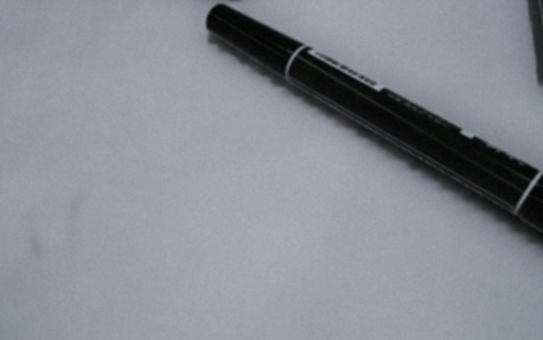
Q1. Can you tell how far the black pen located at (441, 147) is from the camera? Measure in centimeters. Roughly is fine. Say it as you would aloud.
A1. Thirteen centimetres.

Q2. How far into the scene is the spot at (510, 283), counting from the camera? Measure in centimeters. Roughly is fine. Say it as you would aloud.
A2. Twelve centimetres.

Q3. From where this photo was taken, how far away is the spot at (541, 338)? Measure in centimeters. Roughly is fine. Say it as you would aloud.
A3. Twelve centimetres.

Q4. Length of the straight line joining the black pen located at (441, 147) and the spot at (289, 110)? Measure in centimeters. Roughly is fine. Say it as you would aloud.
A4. Four centimetres.

